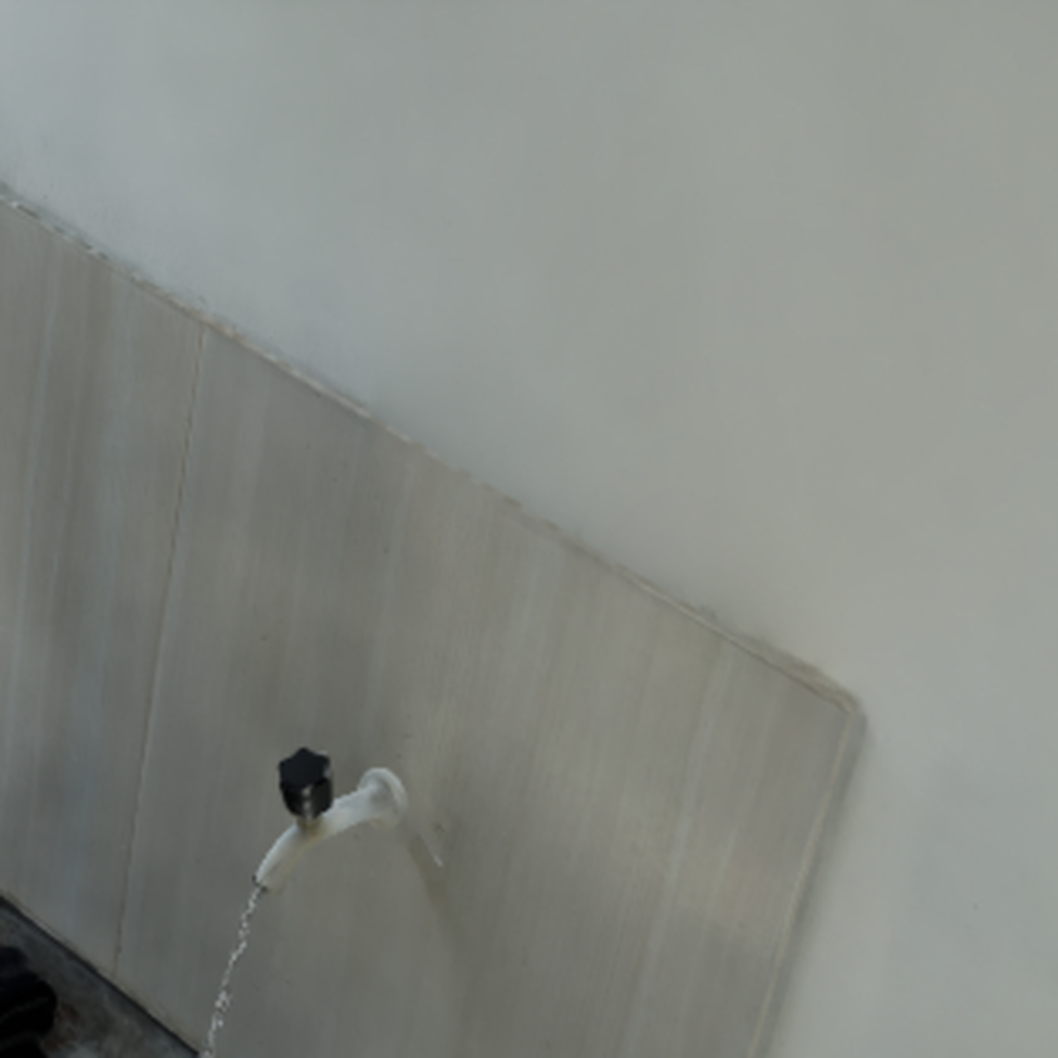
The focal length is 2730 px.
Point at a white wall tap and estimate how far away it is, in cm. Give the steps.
Pixel: (372, 793)
Edges: (252, 878), (400, 788)
Apparent size = √((400 - 252)² + (878 - 788)²) = 173 px
True size ≈ 11.6 cm
Distance = focal length · true size / apparent size = 2730 · 11.6 / 173 = 183.1 cm
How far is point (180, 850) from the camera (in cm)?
197.5
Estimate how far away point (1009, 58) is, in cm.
134.4
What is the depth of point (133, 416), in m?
1.867
